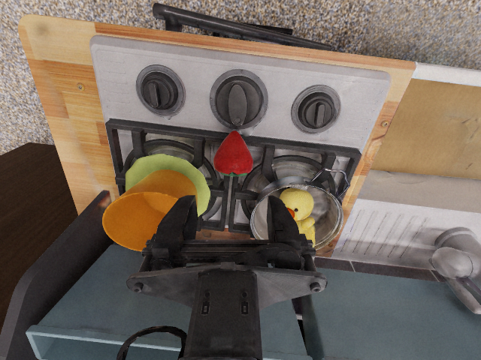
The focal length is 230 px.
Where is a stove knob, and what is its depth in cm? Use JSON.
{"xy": [322, 104], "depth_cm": 21.4}
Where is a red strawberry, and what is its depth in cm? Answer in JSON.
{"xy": [239, 154], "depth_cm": 22.3}
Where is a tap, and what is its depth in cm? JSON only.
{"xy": [454, 265], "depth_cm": 28.3}
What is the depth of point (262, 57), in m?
0.221
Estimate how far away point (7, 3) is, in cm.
65.6
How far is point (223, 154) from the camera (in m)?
0.224
